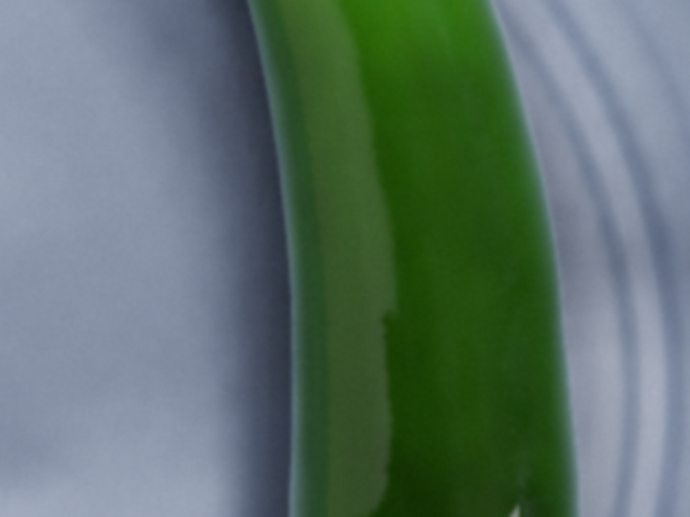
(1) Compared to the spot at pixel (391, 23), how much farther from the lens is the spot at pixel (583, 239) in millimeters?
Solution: 26 mm.
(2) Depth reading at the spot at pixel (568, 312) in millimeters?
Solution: 162 mm.
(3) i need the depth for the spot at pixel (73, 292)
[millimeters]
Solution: 163 mm.
